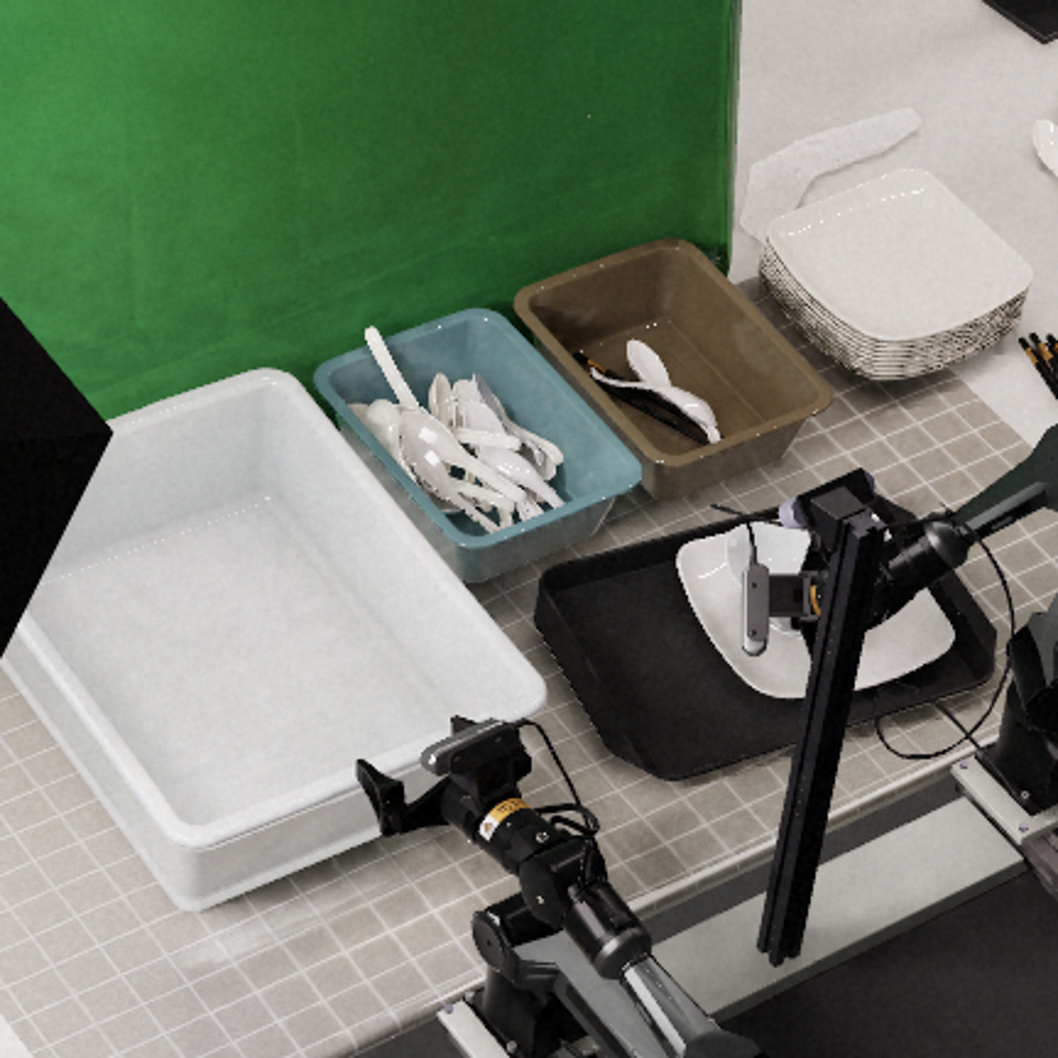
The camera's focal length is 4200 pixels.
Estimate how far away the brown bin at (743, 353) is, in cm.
464.7
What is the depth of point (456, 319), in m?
4.340
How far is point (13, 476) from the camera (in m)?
2.853
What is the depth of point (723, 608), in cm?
420.6
